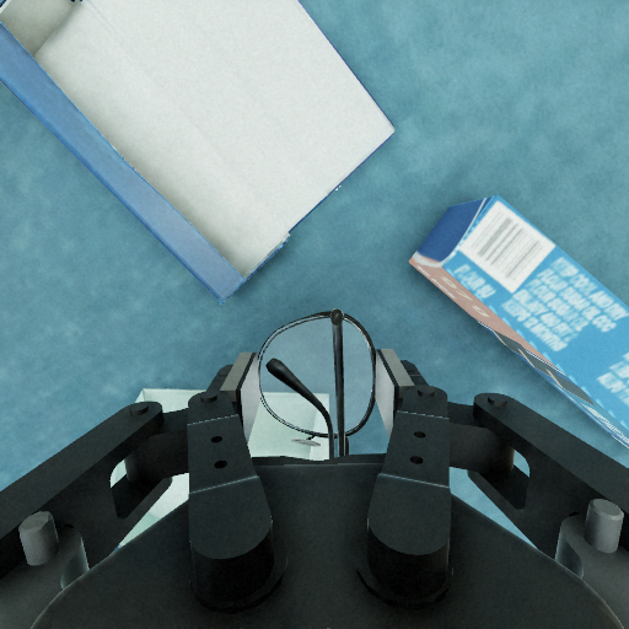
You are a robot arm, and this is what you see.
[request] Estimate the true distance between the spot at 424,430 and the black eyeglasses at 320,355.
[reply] Approximately 7.5 cm.
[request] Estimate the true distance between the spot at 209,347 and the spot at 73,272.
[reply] Approximately 9.5 cm.
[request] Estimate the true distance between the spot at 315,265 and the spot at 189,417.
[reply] Approximately 15.2 cm.
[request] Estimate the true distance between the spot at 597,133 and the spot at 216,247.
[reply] Approximately 23.8 cm.
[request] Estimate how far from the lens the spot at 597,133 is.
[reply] The spot at 597,133 sits about 22.3 cm away.
